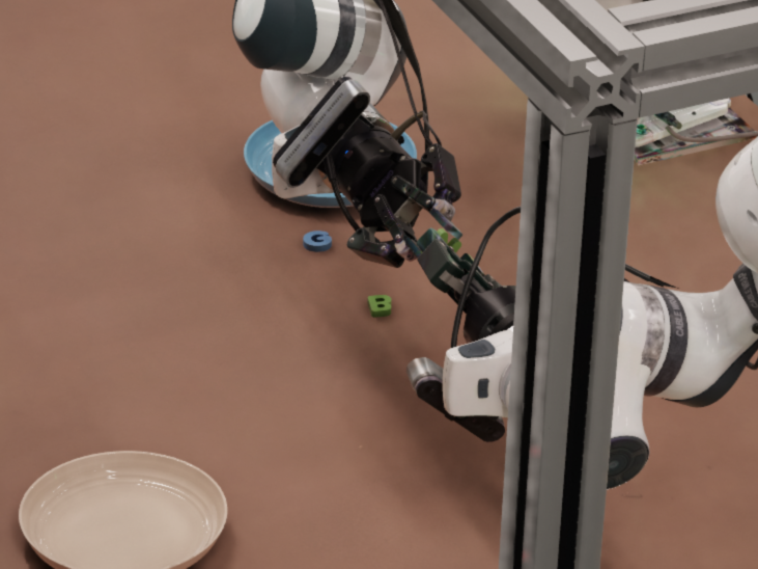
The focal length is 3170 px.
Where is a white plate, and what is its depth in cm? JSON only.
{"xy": [104, 488], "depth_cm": 311.0}
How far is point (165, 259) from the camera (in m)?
3.479
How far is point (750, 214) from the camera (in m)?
2.607
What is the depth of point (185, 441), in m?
3.190
